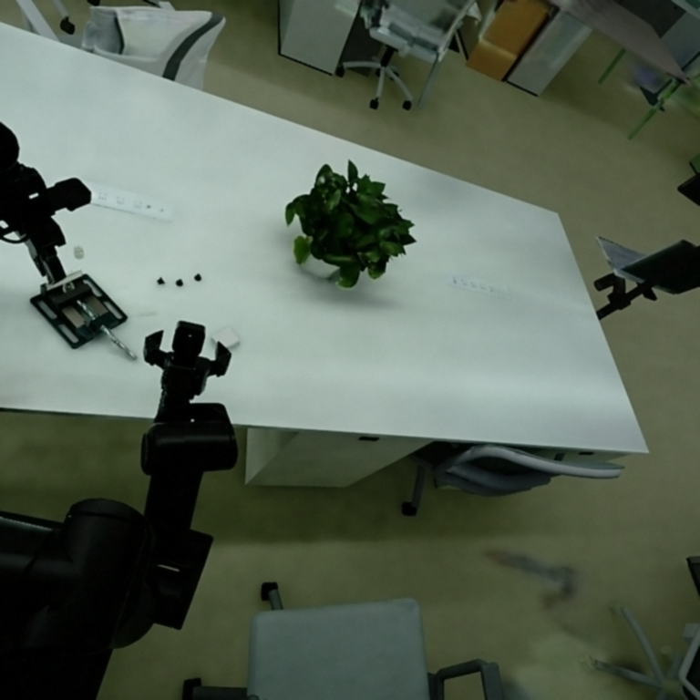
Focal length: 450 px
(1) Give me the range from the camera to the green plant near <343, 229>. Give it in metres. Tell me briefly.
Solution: Somewhere near 1.18 m.
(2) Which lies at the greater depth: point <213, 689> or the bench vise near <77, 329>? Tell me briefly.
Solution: The more distant is point <213, 689>.
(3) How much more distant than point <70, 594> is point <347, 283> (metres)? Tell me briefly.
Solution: Roughly 0.86 m.
